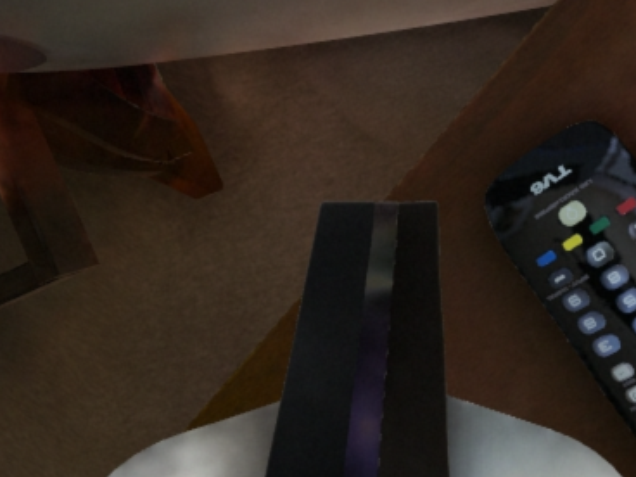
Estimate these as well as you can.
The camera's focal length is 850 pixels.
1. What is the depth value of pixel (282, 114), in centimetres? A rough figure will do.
It's roughly 94 cm from the lens.
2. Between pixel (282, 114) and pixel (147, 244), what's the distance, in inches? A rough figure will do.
The distance is about 9 in.
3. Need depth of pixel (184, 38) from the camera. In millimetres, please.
487 mm or so.
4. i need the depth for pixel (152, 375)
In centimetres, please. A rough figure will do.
Maybe 108 cm.
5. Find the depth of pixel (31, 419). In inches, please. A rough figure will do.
I'd say 46 in.
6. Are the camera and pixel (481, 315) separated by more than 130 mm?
yes
